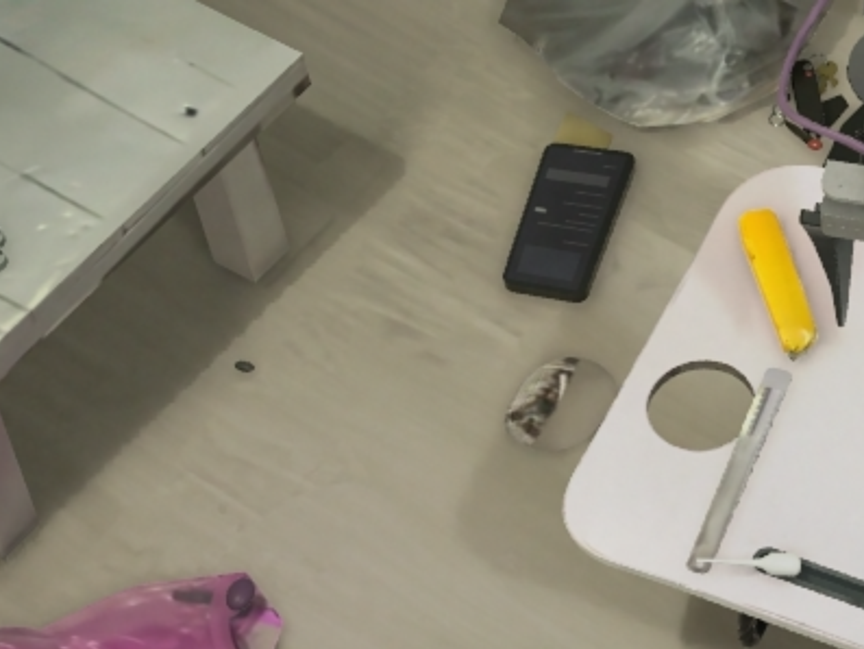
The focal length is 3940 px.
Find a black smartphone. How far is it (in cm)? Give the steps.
Position in the image: (582, 188)
Edges: (524, 206), (611, 235)
Size in the image = √((611 - 524)² + (235 - 206)²) = 92 px
Physical size ≈ 8.4 cm
Depth = focal length · physical size / size in the image = 3940 · 8.4 / 92 = 359.7 cm
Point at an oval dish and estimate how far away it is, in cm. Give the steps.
Position in the image: (571, 406)
Edges: (521, 444), (600, 365)
Size in the image = √((600 - 521)² + (444 - 365)²) = 112 px
Physical size ≈ 10.0 cm
Depth = focal length · physical size / size in the image = 3940 · 10.0 / 112 = 351.8 cm
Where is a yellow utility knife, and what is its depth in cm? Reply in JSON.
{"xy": [780, 266], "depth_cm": 308.4}
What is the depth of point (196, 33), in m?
3.279
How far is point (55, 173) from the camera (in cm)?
321.2
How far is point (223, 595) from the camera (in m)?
3.281
